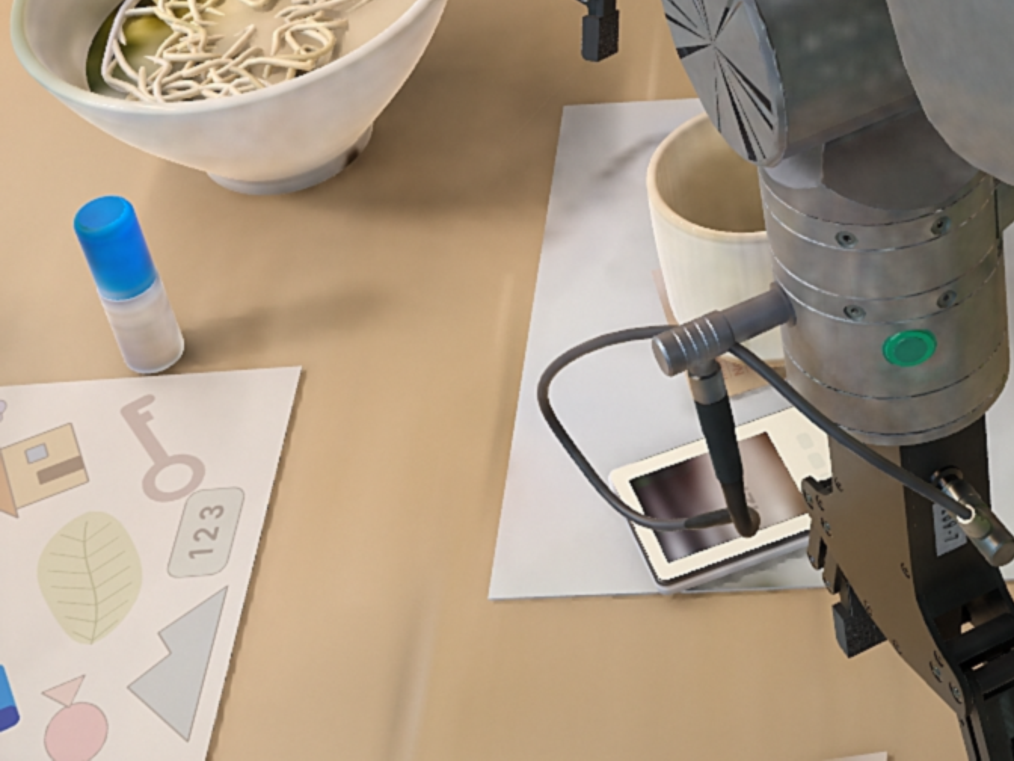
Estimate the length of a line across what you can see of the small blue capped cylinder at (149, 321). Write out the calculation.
Real size ≈ 2.6 cm
Edges: (114, 335), (173, 313)
Apparent size = √((173 − 114)² + (335 − 313)²) = 63 px
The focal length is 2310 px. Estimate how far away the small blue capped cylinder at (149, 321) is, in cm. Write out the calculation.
Distance = focal length × real size ÷ apparent size = 2310 × 2.6 ÷ 63 = 95.3 cm
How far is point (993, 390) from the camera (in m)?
0.57
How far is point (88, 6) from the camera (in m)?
1.08
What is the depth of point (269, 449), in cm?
93.6
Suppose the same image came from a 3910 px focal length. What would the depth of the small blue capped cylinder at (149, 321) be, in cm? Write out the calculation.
Distance = focal length × real size ÷ apparent size = 3910 × 2.6 ÷ 63 = 161.4 cm
